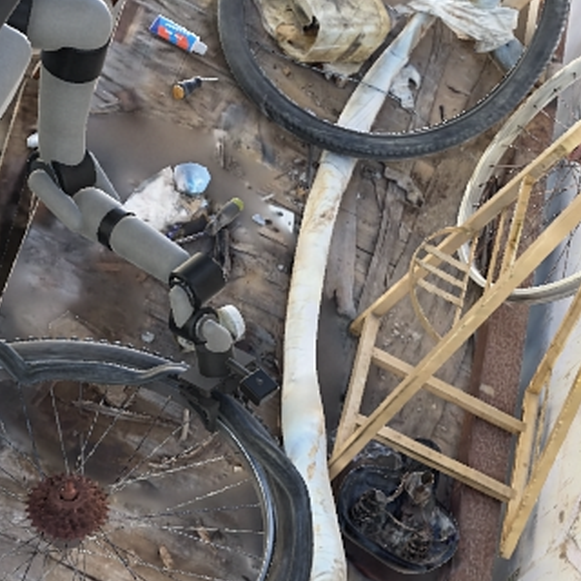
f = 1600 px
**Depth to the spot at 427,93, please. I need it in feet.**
10.7 feet

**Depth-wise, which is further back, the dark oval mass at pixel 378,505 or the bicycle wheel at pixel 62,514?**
the dark oval mass

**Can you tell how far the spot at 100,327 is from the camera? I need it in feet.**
8.6 feet

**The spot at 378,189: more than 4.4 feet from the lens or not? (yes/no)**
yes

